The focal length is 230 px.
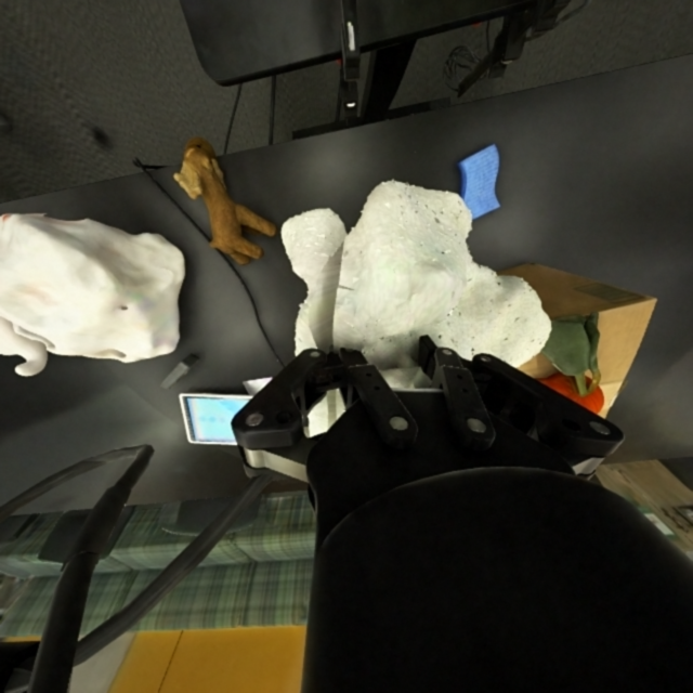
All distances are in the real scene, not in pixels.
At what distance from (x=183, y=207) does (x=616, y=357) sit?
2.819 feet

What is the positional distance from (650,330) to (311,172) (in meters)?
0.994

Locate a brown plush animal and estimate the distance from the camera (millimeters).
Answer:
(204, 169), 404 millimeters

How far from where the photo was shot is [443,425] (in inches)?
3.22

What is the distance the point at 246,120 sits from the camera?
0.955 metres

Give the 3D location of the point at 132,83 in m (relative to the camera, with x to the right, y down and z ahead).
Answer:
(-0.842, -1.034, 0.900)

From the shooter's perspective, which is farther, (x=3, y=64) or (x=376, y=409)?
(x=3, y=64)

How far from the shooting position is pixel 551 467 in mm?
69

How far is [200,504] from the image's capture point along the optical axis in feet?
4.024

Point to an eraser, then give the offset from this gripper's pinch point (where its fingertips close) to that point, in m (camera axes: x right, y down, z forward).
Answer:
(178, 370), offset (-0.508, 0.077, 0.481)

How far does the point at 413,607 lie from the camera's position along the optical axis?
0.093 ft

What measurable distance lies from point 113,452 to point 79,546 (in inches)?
2.79

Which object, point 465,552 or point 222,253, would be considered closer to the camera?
point 465,552

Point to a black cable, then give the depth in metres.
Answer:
[158,185], 0.457 metres

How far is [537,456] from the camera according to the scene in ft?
0.237

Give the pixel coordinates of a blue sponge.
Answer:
(481,199)

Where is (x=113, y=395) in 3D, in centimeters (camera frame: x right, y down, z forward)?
(-78.7, 16.6, 77.1)

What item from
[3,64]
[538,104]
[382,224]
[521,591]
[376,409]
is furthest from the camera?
[3,64]

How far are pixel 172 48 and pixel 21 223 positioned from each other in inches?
41.83

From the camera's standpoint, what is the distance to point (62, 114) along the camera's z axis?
945mm

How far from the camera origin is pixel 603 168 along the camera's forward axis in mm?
457
